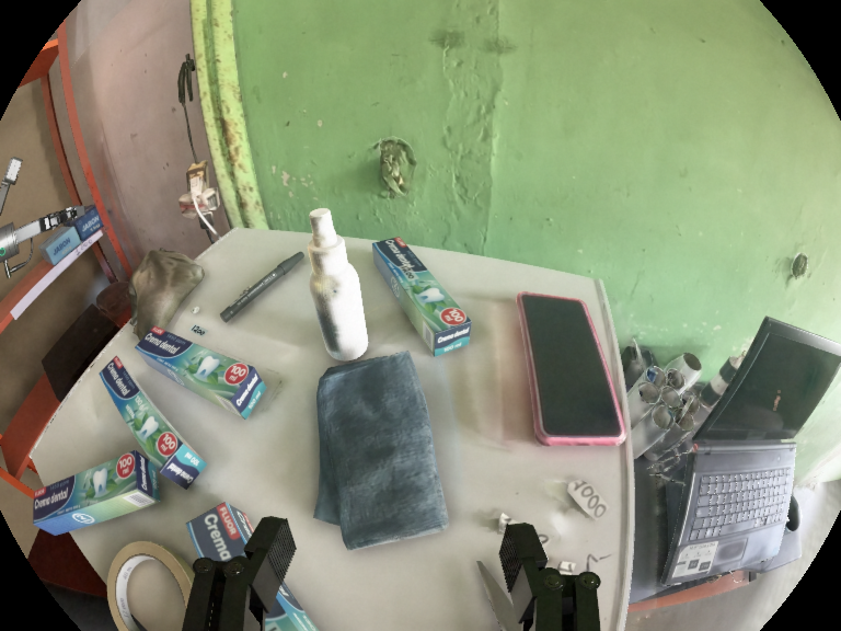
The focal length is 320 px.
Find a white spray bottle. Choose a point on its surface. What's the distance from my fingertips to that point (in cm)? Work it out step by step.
Where the fingertips would meet: at (395, 538), depth: about 8.8 cm
White spray bottle: at (335, 293), depth: about 24.6 cm
Forward = object depth - fingertip depth = 24.6 - 8.8 = 15.8 cm
Right of the fingertips: about -5.9 cm
Down from the fingertips: about -9.2 cm
Distance = sqrt(forward^2 + right^2 + down^2) = sqrt(15.8^2 + (-5.9)^2 + (-9.2)^2) = 19.2 cm
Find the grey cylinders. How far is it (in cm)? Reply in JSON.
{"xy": [655, 432], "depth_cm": 39.3}
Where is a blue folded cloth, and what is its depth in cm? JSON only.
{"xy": [387, 463], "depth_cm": 20.3}
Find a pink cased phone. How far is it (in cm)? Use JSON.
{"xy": [549, 340], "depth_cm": 29.9}
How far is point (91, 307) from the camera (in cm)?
80.4
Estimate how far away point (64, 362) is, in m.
0.59
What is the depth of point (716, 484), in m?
0.30
